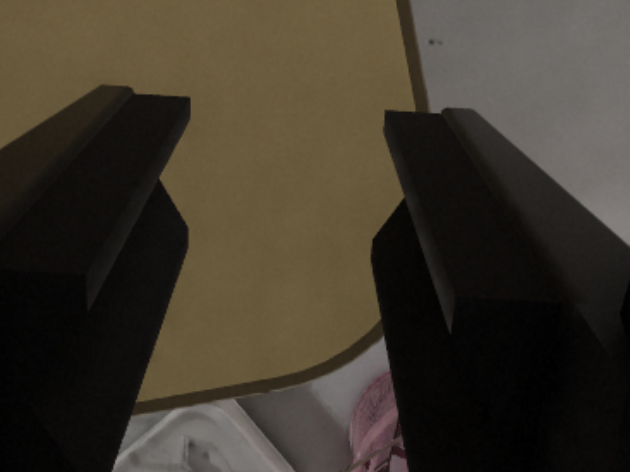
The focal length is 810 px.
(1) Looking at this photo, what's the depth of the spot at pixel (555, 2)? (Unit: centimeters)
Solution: 45.7
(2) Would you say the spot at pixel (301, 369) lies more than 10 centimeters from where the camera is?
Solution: Yep
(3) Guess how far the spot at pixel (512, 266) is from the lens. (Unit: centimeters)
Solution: 6.2
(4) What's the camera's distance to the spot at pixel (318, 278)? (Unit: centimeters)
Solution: 19.9
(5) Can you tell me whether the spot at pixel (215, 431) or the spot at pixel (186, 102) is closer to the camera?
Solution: spot at pixel (186, 102)
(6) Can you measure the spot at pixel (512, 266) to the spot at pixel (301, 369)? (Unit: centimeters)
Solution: 14.3
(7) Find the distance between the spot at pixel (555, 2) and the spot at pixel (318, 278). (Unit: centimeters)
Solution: 32.5
